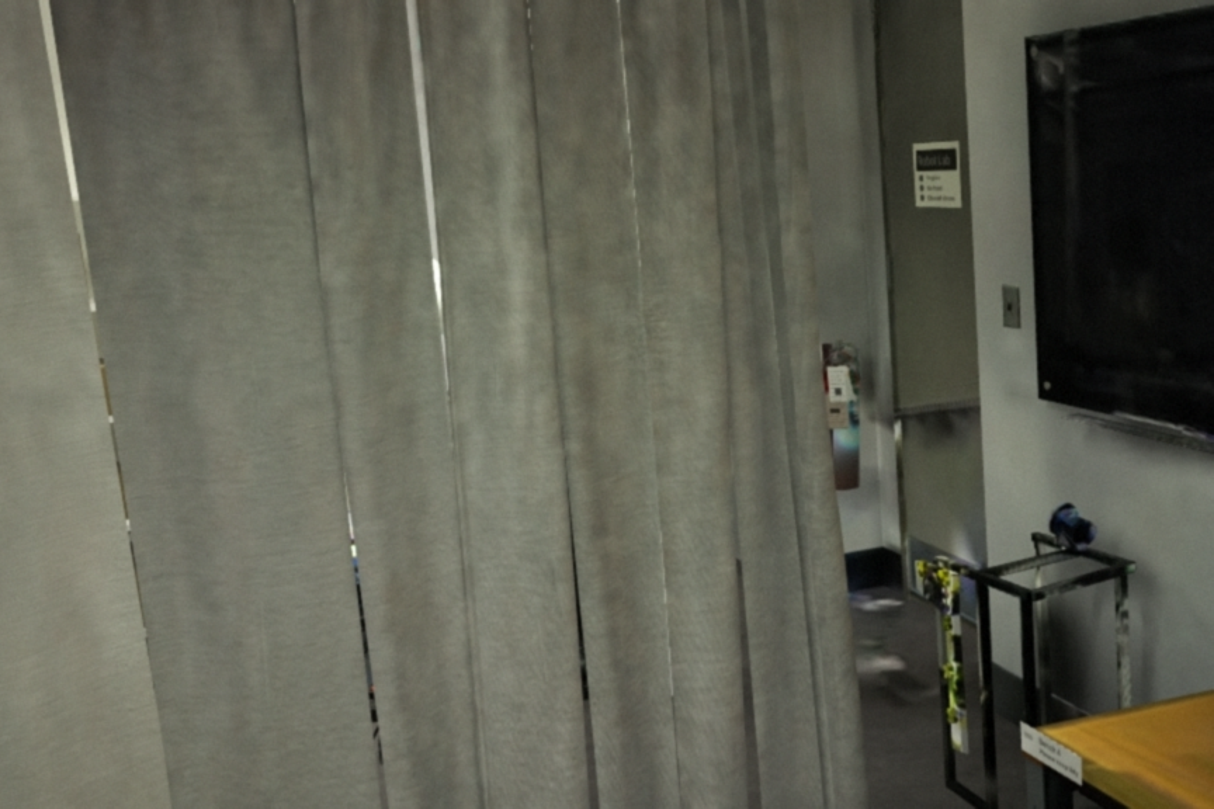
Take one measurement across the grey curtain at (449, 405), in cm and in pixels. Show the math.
True span ≈ 101.6 cm
Endpoints: (115, 435), (822, 372)
Apparent span = √((822 - 115)² + (435 - 372)²) = 710 px
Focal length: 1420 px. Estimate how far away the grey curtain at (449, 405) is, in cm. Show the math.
Distance = focal length × true span / apparent span = 1420 × 101.6 / 710 = 203.2 cm
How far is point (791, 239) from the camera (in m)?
2.037
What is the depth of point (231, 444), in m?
1.944
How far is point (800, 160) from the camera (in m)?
2.012
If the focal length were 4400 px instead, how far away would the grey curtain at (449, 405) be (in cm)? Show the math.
Distance = focal length × true span / apparent span = 4400 × 101.6 / 710 = 629.6 cm
